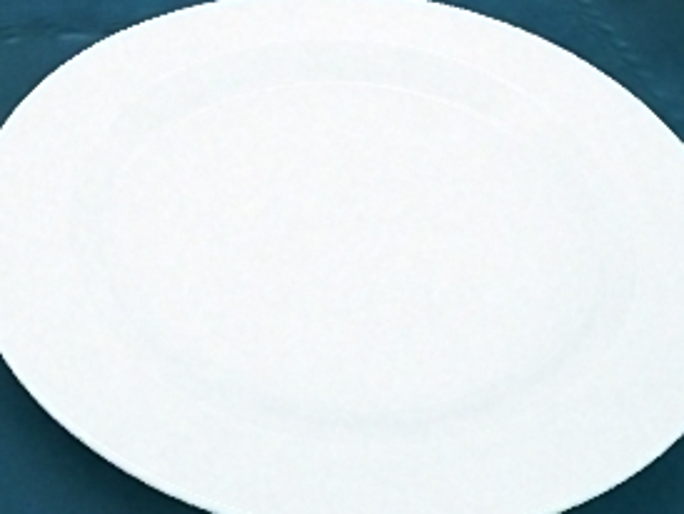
Please report the distance between the lens and the spot at (260, 318). (Unit: inches) No need to be exact.
Approx. 10 in.
The white round plate at pixel (350, 245) is how far from the spot at (273, 383) in inches? No need to be exact.
Approx. 2 in.
Could you estimate how far the spot at (423, 215) is from the camera in inches? No need to be exact.
Approx. 11 in.
Using depth, how far is the spot at (413, 477) from the spot at (253, 73) in inches? No need to be exact.
Approx. 6 in.
Compare the spot at (413, 477) with the white round plate at pixel (350, 245): which one is closer to the camera?
The spot at (413, 477).
Which is closer: the spot at (273, 383), the spot at (253, 73)?
The spot at (273, 383).
Length of the straight line joining the spot at (570, 512) and the spot at (423, 215) in inches? No need to be exact.
Approx. 4 in.
How far off is the spot at (612, 130) from whoever took this picture in inches? No need to be exact.
Approx. 11 in.
